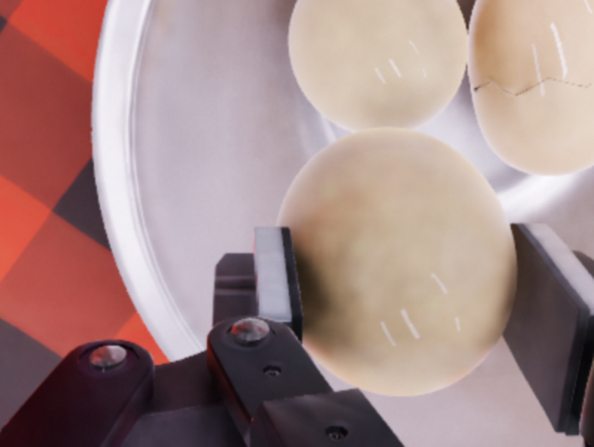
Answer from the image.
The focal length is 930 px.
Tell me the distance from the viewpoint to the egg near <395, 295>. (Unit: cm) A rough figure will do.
14 cm.
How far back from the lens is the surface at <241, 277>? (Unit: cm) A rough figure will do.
15 cm.
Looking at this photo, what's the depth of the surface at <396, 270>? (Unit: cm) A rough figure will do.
15 cm.
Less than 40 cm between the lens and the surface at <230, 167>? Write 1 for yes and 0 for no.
1
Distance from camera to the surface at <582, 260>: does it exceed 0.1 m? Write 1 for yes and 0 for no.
1
